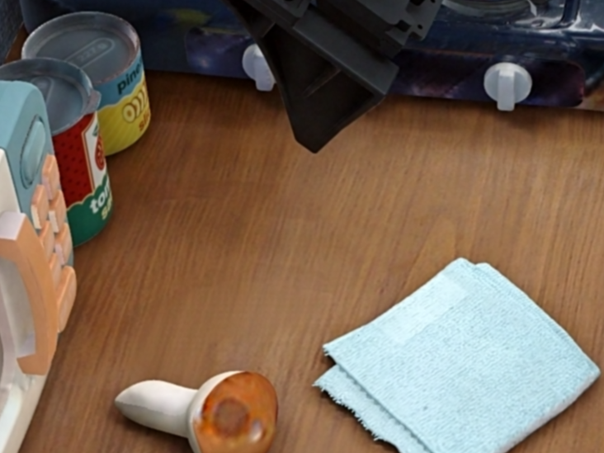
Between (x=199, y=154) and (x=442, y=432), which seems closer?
(x=442, y=432)

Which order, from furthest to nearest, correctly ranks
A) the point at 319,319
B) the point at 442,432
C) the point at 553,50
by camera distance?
the point at 553,50 → the point at 319,319 → the point at 442,432

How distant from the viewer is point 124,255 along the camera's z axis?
1116mm

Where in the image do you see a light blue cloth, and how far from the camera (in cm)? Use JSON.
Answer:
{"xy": [469, 369], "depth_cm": 102.8}

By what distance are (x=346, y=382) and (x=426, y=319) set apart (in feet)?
0.182

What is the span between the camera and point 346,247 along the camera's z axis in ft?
3.641

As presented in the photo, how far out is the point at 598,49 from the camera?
1146 mm

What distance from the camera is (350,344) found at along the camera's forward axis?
104.7 cm

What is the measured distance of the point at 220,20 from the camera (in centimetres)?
118.9

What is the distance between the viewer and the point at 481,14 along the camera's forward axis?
3.852 feet

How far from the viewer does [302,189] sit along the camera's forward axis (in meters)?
1.144

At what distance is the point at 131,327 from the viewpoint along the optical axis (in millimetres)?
1078

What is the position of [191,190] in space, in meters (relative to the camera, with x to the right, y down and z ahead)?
(-0.062, -0.020, 1.150)

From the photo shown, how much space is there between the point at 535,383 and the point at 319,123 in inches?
6.82

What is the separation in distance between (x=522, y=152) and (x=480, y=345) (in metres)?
0.157

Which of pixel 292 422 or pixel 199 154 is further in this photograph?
pixel 199 154

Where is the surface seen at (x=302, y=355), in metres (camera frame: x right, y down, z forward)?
(0.000, 0.066, 1.057)

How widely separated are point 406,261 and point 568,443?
14.8 centimetres
